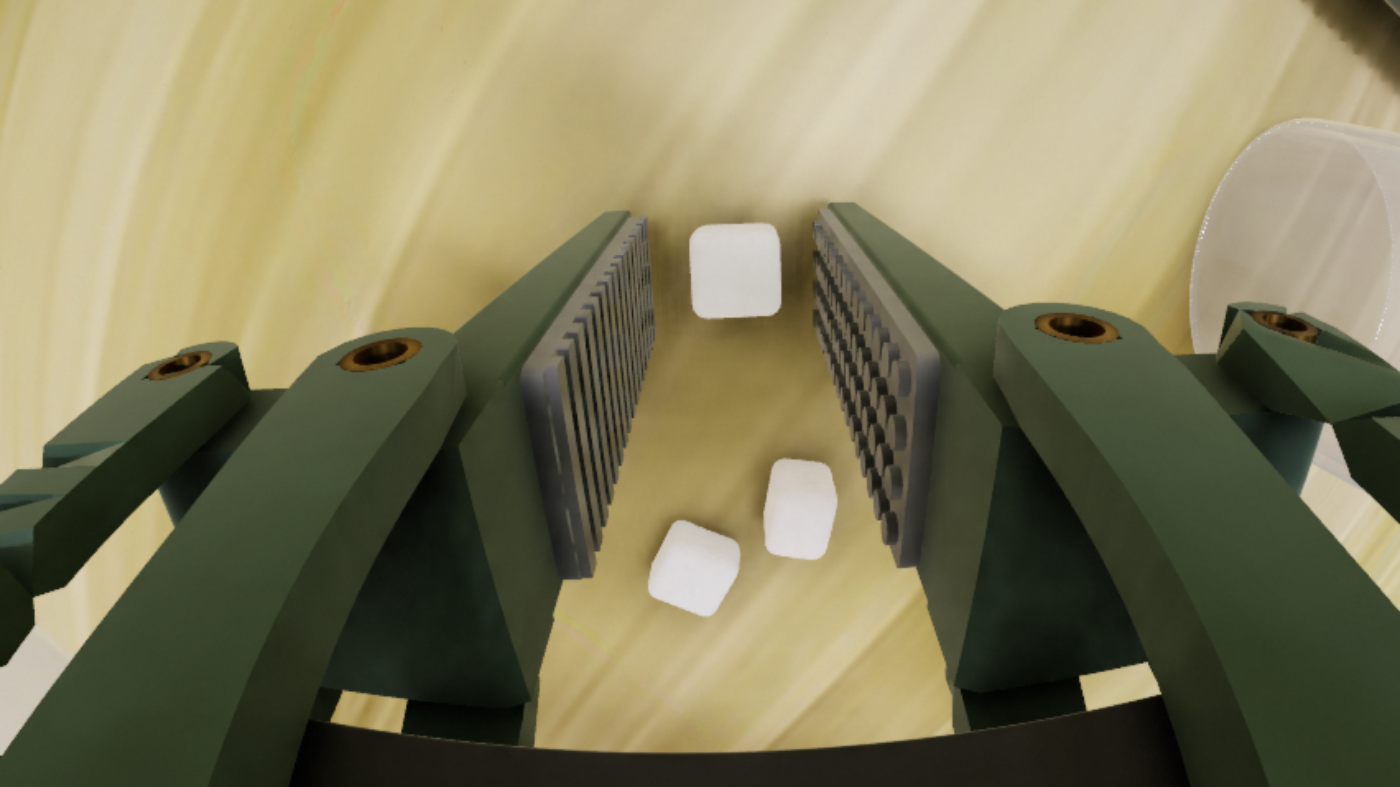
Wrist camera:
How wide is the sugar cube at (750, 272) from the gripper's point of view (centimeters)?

Maybe 1.6 centimetres.

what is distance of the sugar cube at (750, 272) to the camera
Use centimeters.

Roughly 12.3 centimetres.

